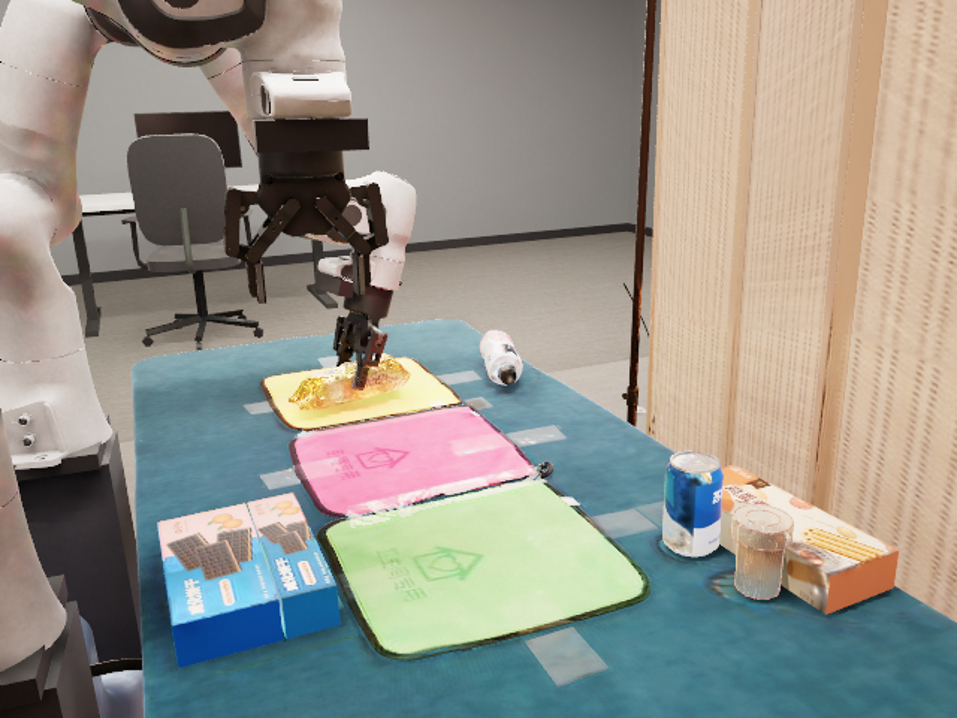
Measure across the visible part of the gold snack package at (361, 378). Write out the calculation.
True span ≈ 19.4 cm
Edges: (290, 396), (405, 368)
Span in the image = √((405 - 290)² + (396 - 368)²) = 118 px
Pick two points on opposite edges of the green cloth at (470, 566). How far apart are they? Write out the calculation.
True span ≈ 28.7 cm
Edges: (353, 590), (607, 539)
Span in the image = √((607 - 353)² + (590 - 539)²) = 259 px
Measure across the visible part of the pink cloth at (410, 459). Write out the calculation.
True span ≈ 29.1 cm
Edges: (306, 477), (509, 443)
Span in the image = √((509 - 306)² + (477 - 443)²) = 206 px
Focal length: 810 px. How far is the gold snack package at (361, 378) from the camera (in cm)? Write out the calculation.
Distance from the camera = focal length · true span / span in the image = 810 · 19.4 / 118 = 133.2 cm
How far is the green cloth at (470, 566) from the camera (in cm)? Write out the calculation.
Distance from the camera = focal length · true span / span in the image = 810 · 28.7 / 259 = 89.8 cm
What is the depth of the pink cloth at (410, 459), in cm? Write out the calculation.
Distance from the camera = focal length · true span / span in the image = 810 · 29.1 / 206 = 114.4 cm
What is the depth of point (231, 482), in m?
1.092
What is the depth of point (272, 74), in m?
0.665
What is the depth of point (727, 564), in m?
0.866
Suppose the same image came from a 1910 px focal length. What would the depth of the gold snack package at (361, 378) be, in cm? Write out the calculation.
Distance from the camera = focal length · true span / span in the image = 1910 · 19.4 / 118 = 314.0 cm
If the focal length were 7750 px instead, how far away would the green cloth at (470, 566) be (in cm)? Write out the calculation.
Distance from the camera = focal length · true span / span in the image = 7750 · 28.7 / 259 = 858.8 cm
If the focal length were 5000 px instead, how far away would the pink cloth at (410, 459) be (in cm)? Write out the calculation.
Distance from the camera = focal length · true span / span in the image = 5000 · 29.1 / 206 = 706.3 cm
